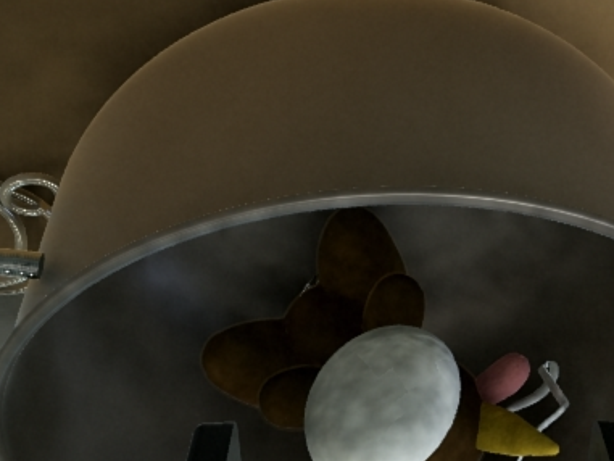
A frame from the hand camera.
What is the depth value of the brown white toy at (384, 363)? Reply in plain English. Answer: The range from the camera to the brown white toy at (384, 363) is 165 mm.
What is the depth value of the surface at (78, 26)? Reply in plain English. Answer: The range from the camera to the surface at (78, 26) is 166 mm.
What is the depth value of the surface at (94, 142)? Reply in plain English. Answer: The range from the camera to the surface at (94, 142) is 143 mm.
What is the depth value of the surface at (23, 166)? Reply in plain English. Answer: The range from the camera to the surface at (23, 166) is 191 mm.
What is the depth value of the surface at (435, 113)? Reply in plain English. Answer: The range from the camera to the surface at (435, 113) is 118 mm.
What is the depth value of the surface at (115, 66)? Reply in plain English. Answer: The range from the camera to the surface at (115, 66) is 172 mm.
